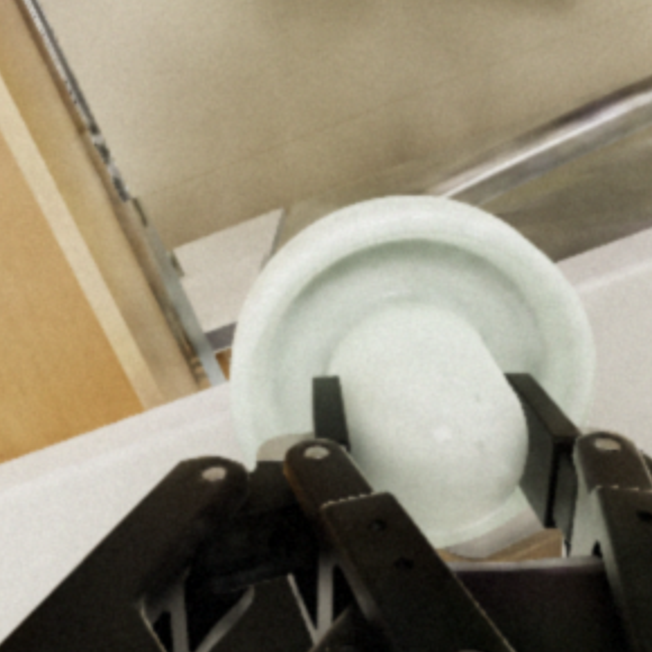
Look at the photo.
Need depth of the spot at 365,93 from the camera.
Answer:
104.9 cm
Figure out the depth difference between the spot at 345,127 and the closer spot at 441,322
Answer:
90.2 cm
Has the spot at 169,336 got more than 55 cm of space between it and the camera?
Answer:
no
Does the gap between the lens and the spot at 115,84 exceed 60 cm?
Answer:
yes
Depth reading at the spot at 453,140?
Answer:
107.4 cm
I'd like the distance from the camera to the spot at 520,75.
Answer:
104.2 cm
